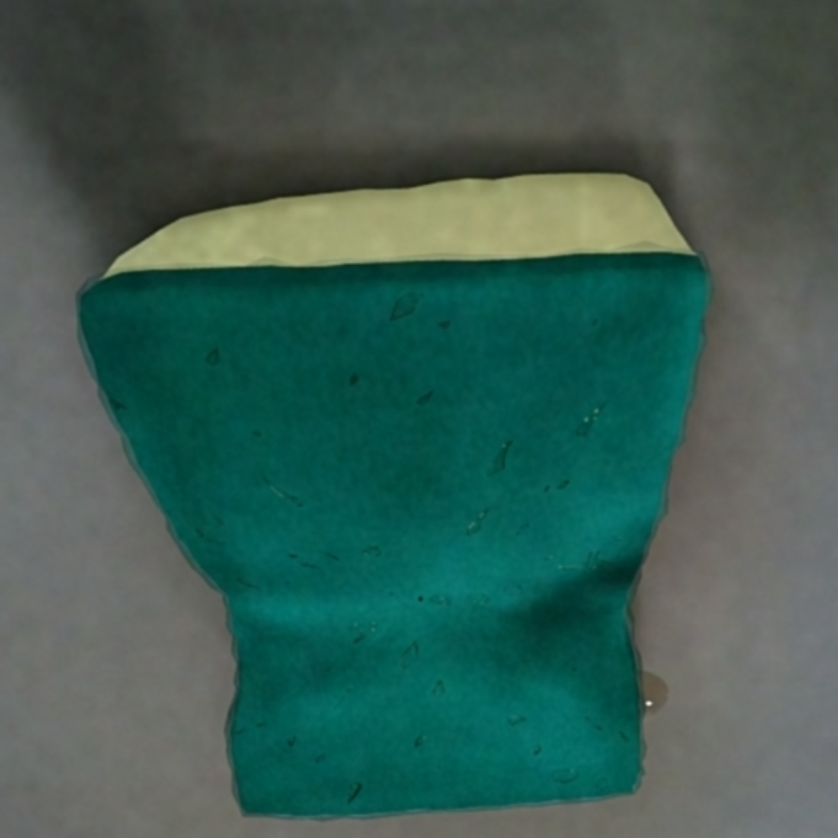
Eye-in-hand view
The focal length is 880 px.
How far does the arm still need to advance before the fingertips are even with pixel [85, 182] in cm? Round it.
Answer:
5cm
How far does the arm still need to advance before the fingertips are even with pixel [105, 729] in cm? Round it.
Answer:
10cm
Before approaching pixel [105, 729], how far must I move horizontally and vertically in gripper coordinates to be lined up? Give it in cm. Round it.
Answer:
7cm left and 6cm down
